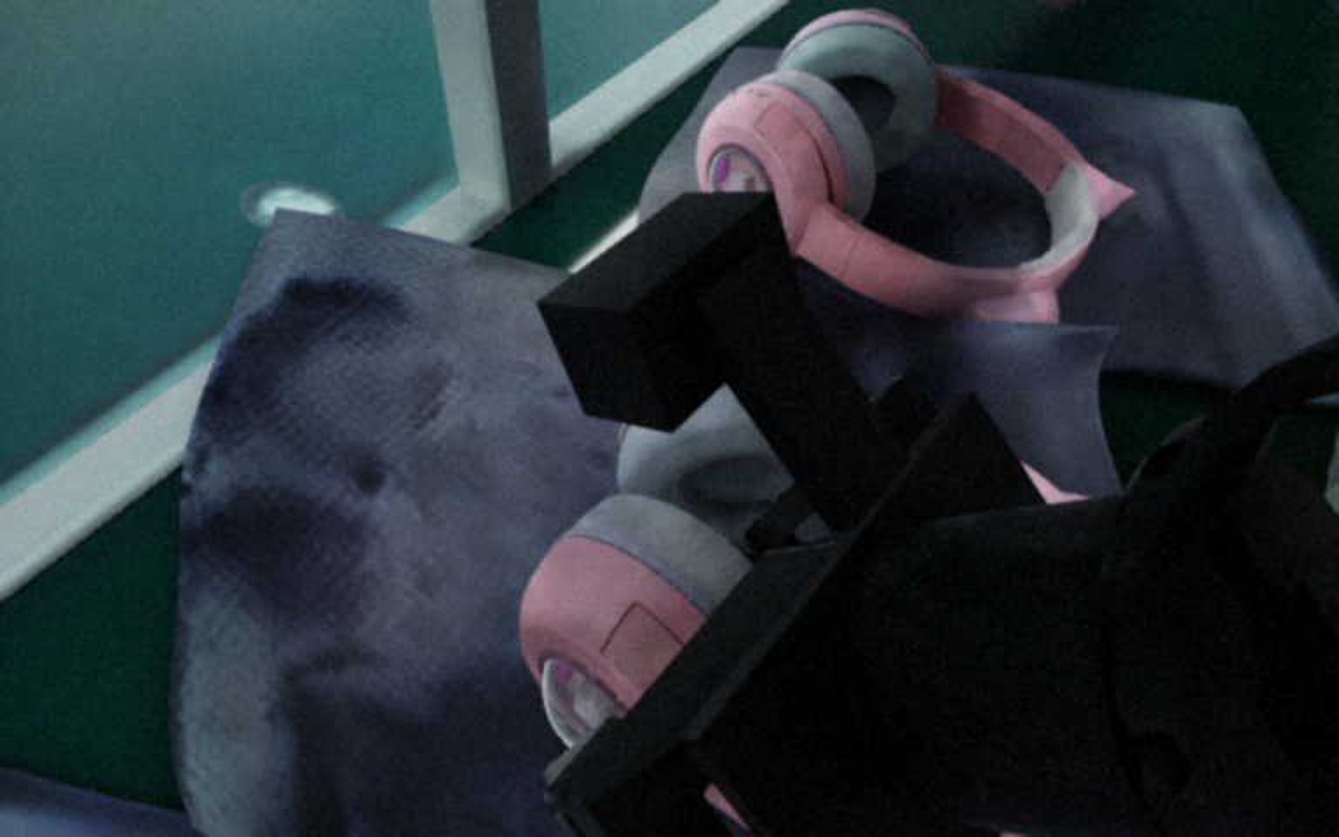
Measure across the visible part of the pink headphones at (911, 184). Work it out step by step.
True span: about 17.4 cm
Opposite edges: (759, 78), (1060, 287)
Apparent span = sqrt((1060 - 759)^2 + (287 - 78)^2) = 366 px
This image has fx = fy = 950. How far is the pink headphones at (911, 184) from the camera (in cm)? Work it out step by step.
Depth = focal length * true span / apparent span = 950 * 17.4 / 366 = 45.2 cm
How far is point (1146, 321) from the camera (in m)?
0.470
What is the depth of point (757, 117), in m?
0.444
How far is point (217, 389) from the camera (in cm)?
43.0
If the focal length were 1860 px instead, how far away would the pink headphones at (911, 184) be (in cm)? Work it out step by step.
Depth = focal length * true span / apparent span = 1860 * 17.4 / 366 = 88.4 cm
